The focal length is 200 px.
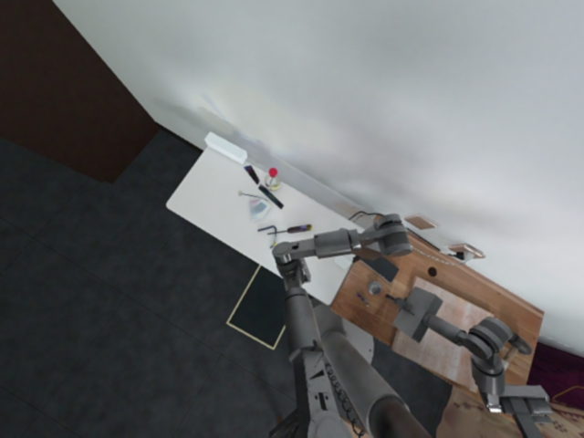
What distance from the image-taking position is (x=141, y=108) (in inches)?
57.62

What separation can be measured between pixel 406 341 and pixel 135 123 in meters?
2.134

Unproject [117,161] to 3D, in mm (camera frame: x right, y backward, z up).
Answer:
(-1319, -1518, 430)

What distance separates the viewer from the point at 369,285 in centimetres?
87.8

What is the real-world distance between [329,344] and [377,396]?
48.3 cm

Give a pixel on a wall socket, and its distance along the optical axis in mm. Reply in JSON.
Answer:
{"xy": [454, 247], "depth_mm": 838}

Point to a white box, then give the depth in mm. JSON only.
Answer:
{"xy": [238, 153], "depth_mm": 899}

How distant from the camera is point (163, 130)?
1678 millimetres

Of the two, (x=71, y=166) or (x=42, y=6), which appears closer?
(x=42, y=6)

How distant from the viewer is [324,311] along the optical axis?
128.7 cm

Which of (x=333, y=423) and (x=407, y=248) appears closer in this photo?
(x=333, y=423)

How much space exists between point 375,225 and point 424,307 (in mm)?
360

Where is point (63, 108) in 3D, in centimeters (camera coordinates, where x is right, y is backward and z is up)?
(-122.7, -108.0, 59.5)

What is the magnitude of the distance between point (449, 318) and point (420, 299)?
0.327m

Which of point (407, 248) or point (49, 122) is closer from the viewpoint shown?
point (407, 248)

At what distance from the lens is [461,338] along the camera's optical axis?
0.554m

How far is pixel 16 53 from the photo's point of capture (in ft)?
2.798

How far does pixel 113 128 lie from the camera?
1.364 meters

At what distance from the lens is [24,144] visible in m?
1.025
